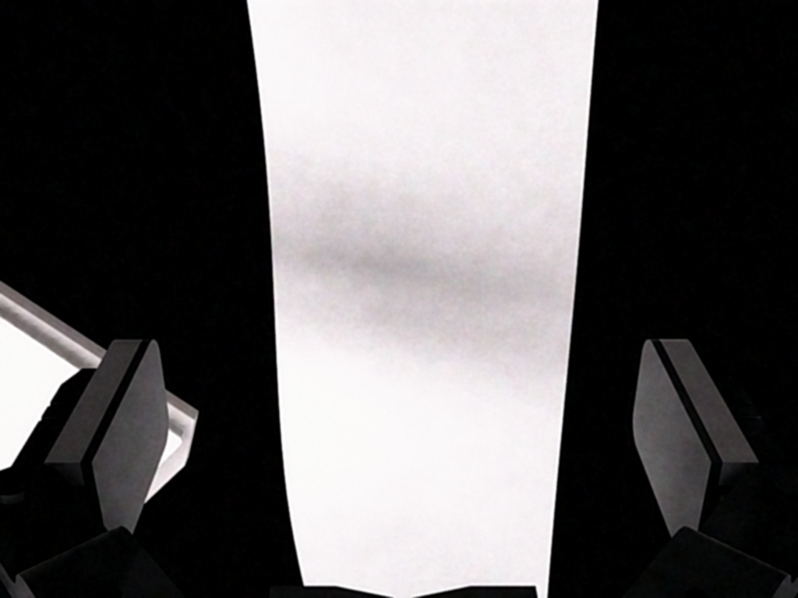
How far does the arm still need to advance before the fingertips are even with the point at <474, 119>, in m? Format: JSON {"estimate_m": 0.035}
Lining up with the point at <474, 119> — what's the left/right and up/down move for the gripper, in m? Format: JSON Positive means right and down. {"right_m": 0.015, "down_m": -0.037}
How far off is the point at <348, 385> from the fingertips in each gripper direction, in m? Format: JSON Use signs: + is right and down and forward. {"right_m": -0.012, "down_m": 0.028, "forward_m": 0.036}
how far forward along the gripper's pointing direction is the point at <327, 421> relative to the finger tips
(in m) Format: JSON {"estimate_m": 0.036}
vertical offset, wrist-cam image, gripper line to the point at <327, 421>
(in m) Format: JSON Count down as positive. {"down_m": 0.038}
